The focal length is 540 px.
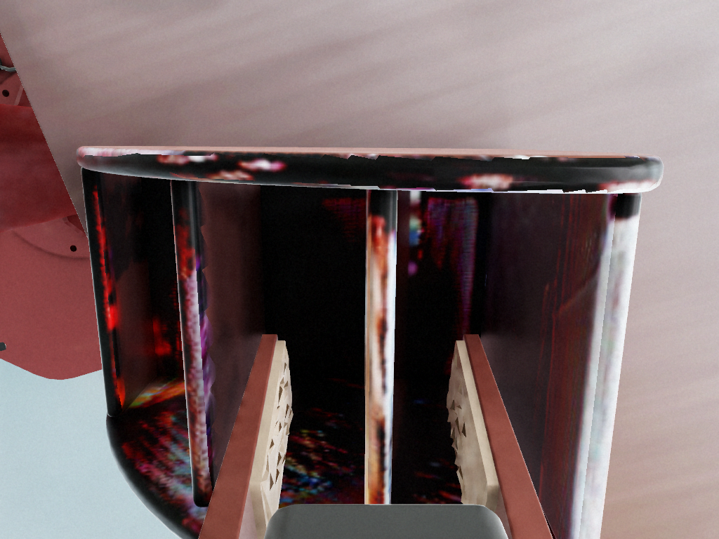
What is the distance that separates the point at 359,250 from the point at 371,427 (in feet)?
0.349

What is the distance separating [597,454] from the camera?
115 mm

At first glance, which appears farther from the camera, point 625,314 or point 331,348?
point 331,348

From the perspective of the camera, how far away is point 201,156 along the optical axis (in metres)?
0.109

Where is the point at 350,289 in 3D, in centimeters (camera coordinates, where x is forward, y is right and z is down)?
(21.8, -0.4, 0.8)

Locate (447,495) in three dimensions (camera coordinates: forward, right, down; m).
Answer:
(0.151, 0.025, 0.064)

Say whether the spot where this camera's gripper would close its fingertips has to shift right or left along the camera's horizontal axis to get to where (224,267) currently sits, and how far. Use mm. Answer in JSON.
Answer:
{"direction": "left", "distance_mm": 41}

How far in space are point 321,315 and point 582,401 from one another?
12.2 centimetres

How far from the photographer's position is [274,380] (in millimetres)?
116

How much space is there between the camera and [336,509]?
0.053 meters

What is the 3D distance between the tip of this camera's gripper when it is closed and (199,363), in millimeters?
43

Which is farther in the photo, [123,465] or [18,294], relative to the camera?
[18,294]

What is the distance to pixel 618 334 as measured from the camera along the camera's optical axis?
0.356 feet

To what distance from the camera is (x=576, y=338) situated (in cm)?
12.1

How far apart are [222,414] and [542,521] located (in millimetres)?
95

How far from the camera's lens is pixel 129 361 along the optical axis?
0.199 meters

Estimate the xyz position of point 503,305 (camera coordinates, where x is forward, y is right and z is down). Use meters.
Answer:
(0.187, 0.050, 0.013)

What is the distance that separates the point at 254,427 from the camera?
4.13 inches

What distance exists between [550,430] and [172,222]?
15.5 cm

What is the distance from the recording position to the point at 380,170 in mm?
94

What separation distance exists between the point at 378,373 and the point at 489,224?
0.113 metres

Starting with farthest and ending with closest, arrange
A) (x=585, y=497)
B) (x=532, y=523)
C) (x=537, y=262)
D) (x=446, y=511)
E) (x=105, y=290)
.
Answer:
(x=105, y=290) > (x=537, y=262) > (x=585, y=497) > (x=532, y=523) > (x=446, y=511)

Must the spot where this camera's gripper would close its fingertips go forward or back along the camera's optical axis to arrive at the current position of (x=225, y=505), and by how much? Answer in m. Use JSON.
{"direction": "back", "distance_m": 0.042}

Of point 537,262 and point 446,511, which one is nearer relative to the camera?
point 446,511

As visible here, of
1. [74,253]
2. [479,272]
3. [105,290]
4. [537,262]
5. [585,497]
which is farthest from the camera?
[74,253]

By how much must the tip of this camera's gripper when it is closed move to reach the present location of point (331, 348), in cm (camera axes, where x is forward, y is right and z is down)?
(9.0, -1.4, 0.7)

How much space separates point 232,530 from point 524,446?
0.337 feet
